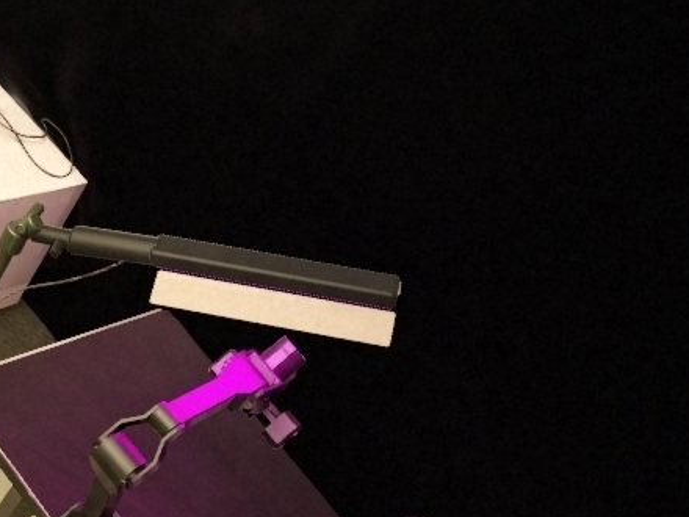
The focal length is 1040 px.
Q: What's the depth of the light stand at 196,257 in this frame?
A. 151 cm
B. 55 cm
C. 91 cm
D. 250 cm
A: A.
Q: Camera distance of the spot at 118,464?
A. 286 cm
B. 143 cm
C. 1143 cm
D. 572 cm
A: B.
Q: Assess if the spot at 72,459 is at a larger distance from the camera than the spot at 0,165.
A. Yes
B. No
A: B.
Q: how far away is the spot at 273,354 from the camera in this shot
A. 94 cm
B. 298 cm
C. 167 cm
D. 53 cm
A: C.
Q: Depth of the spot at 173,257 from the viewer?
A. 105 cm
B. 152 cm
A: B.
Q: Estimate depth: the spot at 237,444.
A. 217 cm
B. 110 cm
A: A.
